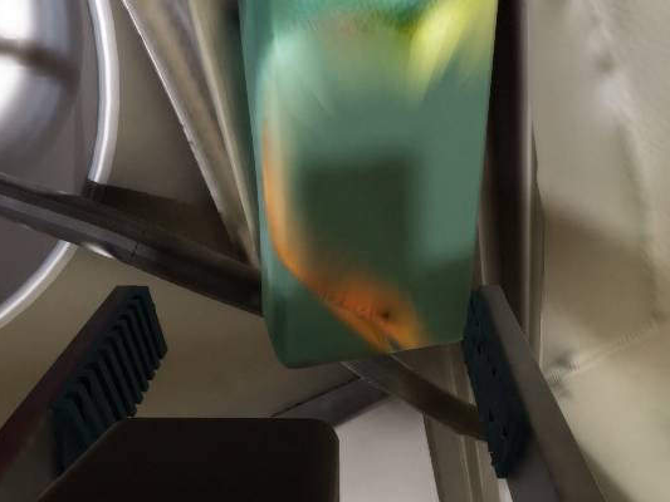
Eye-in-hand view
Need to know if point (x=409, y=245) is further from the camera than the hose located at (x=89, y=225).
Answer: no
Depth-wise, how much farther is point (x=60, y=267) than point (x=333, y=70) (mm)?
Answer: around 95 mm
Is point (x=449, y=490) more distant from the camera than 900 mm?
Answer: no
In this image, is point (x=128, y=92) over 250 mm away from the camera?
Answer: no
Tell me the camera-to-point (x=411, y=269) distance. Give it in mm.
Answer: around 132 mm
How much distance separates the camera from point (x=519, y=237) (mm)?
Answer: around 205 mm
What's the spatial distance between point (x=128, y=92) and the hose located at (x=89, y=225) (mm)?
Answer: around 51 mm
